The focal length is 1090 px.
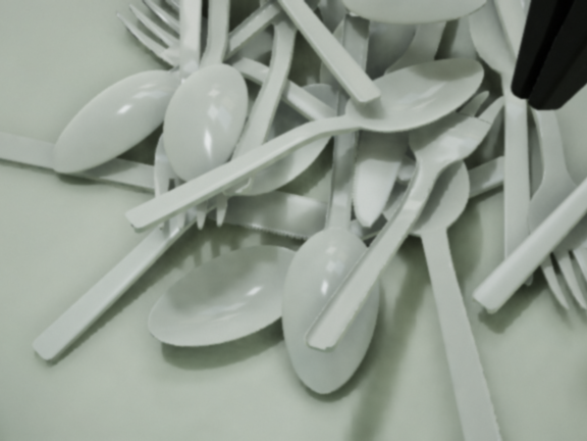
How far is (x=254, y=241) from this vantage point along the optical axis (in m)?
0.38

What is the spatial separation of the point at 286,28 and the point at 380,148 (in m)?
0.06

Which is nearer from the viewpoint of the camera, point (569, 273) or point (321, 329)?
point (321, 329)

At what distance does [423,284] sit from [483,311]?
0.02 meters

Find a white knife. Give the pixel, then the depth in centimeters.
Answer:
(371, 162), 37.0 centimeters

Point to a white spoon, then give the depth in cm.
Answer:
(198, 140), 36.0 cm

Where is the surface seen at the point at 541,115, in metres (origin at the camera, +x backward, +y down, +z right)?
(-0.376, -0.036, 0.086)

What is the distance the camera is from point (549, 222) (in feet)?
1.17

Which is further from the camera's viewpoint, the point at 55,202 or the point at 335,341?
the point at 55,202

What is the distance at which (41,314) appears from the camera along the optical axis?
0.37 m

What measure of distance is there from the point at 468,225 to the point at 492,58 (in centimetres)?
7.0

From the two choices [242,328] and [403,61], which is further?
[403,61]

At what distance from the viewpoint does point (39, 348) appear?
356 millimetres

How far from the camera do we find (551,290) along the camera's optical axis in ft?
1.14

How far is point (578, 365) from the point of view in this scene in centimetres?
34.2

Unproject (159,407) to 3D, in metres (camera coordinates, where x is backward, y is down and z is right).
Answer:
(-0.345, 0.059, -0.042)

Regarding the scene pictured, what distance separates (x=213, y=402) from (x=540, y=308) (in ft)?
0.36

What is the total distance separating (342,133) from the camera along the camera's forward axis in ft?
1.18

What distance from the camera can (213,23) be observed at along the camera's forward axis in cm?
41.1
